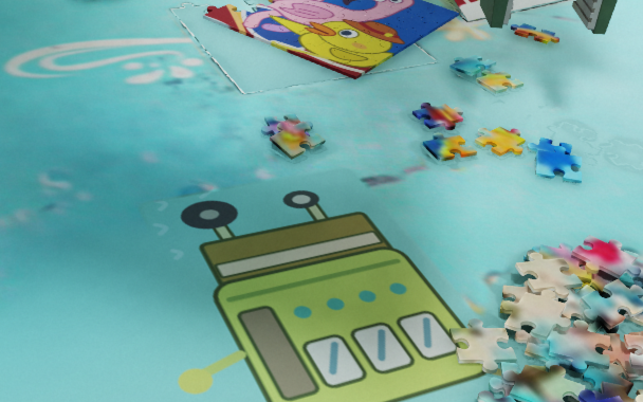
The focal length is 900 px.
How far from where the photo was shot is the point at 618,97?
42.0 cm

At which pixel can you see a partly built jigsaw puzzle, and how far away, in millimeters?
[343, 36], 441 millimeters

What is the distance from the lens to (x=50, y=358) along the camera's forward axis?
0.839 ft

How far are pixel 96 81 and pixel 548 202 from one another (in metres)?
0.195

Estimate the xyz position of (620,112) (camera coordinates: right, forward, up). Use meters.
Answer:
(0.136, 0.408, 0.040)

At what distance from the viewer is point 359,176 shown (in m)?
0.346

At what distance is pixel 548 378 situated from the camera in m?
0.258

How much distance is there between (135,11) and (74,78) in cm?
7.6

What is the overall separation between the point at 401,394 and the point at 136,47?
23.1 cm

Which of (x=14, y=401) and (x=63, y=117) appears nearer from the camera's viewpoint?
(x=14, y=401)

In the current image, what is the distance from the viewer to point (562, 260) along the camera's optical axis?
301mm

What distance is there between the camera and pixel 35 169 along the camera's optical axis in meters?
0.330

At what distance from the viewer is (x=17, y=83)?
380 millimetres

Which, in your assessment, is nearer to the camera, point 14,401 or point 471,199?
point 14,401

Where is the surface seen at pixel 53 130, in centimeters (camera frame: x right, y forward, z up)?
(-10.5, 35.2, 2.7)

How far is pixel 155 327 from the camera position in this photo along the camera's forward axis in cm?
26.9

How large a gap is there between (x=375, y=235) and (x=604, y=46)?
218mm

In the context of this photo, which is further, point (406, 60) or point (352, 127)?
point (406, 60)
